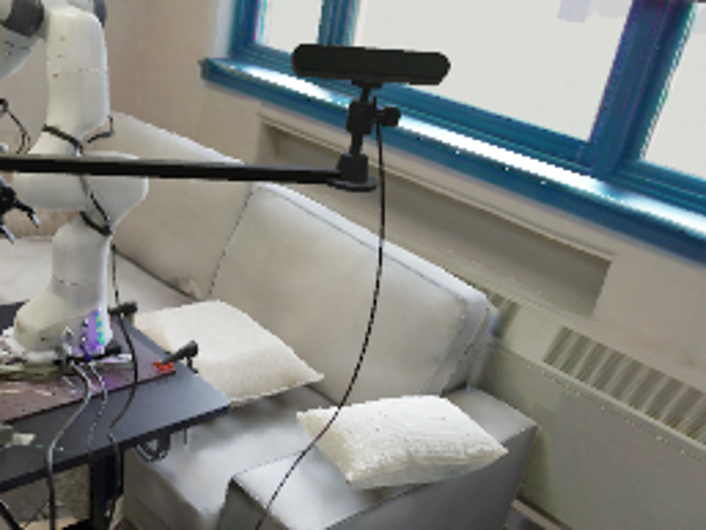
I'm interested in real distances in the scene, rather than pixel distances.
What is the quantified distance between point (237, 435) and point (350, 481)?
41.6 cm

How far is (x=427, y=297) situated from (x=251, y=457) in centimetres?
64.8

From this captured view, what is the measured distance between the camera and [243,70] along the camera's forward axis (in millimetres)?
3201

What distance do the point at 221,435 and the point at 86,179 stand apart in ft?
2.732

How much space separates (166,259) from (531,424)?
4.614 ft

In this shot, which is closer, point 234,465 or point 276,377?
point 234,465

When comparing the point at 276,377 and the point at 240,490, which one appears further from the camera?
the point at 276,377

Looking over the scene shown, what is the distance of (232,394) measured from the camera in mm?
2078

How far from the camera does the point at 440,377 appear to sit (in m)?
2.262

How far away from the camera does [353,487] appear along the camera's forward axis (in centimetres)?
183.8

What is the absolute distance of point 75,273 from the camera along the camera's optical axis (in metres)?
1.578

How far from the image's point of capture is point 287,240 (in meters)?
2.607

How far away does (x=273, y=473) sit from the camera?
186.5cm

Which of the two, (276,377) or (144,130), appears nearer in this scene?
(276,377)

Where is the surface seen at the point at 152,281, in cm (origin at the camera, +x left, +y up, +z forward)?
(72.7, -5.3, 298.3)

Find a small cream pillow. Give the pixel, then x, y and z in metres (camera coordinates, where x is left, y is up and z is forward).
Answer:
[391,440], at (-0.089, -0.393, 1.860)

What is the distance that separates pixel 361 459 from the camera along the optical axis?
1820mm

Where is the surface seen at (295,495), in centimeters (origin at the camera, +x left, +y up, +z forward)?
(12.3, -51.1, 180.6)
